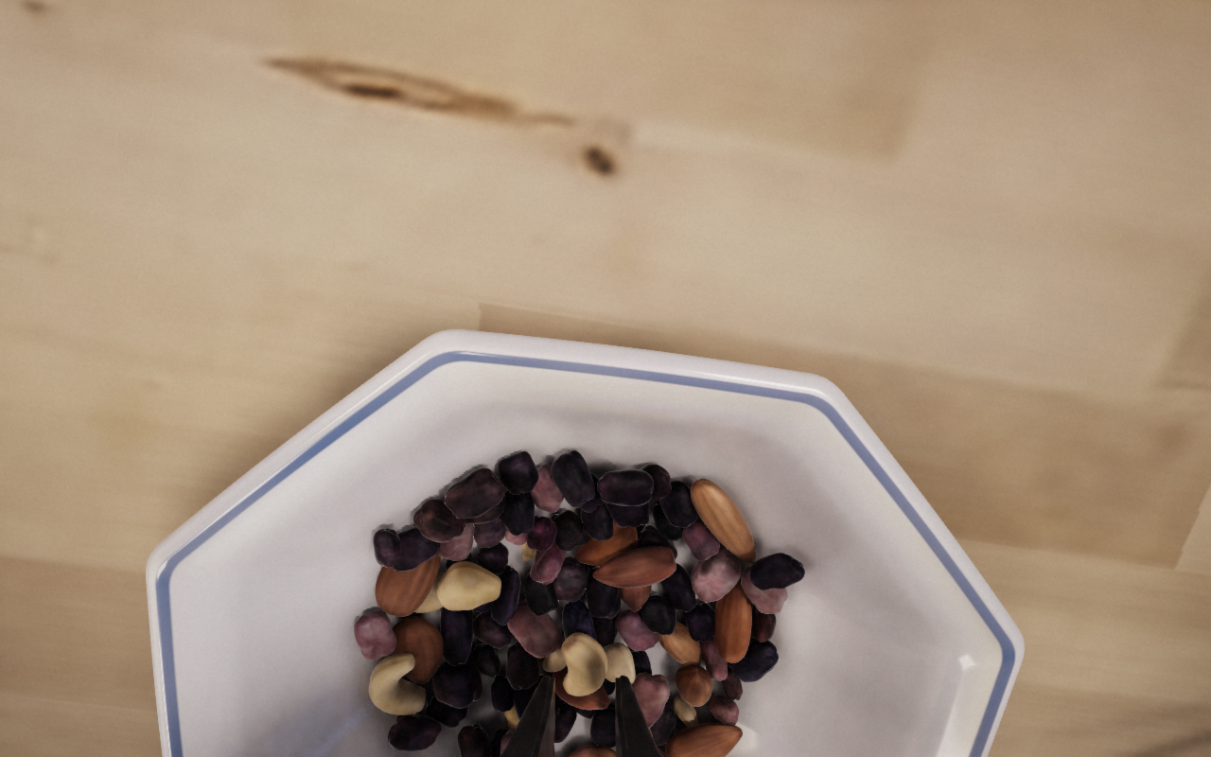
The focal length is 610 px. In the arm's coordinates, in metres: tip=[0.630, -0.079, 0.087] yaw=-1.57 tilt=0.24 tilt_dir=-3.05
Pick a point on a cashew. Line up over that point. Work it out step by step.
Cashew: pixel (583, 650)
Where the gripper would land: (585, 671)
Error right in the picture ≈ -0.001 m
Error up in the picture ≈ 0.005 m
Picture right, in the arm's axes = (cos(yaw), sin(yaw)) = (cos(-1.57), sin(-1.57)) = (0.001, -1.000)
Picture up, in the arm's axes = (-sin(yaw), cos(yaw)) = (1.000, 0.001)
Move = error right × picture right + error up × picture up = -0.001 × (0.001, -1.000) + 0.005 × (1.000, 0.001) = (0.005, 0.001) m
Target = tip + move = (0.630, -0.079) + (0.005, 0.001) = (0.635, -0.078) m
Length of the move = √(0.005² + 0.001²) = 0.005 m
Lined up already (within 0.02 m)? 0.005 < 0.02, so yes
